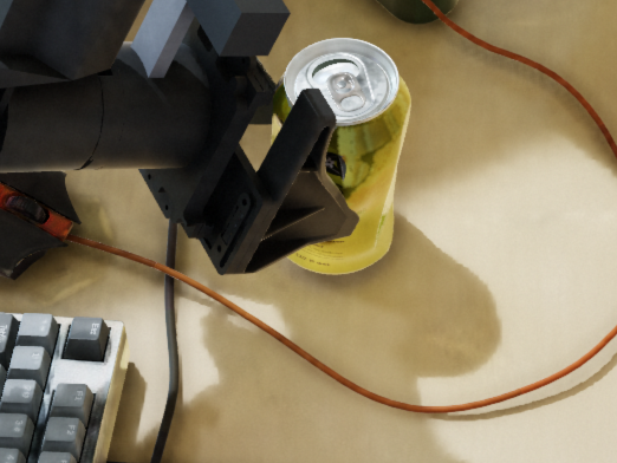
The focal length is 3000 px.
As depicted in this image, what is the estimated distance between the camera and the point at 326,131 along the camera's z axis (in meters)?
1.323

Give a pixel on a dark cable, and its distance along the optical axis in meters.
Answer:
(168,287), 1.468 meters

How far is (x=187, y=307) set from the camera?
1.467m

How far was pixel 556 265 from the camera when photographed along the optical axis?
1483mm

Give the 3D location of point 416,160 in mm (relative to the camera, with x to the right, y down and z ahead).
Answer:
(55, -36, 1523)

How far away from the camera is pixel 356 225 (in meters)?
1.425

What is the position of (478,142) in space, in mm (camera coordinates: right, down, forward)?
(86, -46, 1530)

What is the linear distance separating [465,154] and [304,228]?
0.152 metres

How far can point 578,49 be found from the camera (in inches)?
61.76

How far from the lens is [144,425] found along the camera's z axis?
1.425 metres

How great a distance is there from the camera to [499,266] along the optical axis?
148.2 cm

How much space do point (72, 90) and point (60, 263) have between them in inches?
7.84

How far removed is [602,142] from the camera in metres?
1.530

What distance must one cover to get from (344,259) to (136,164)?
153 millimetres
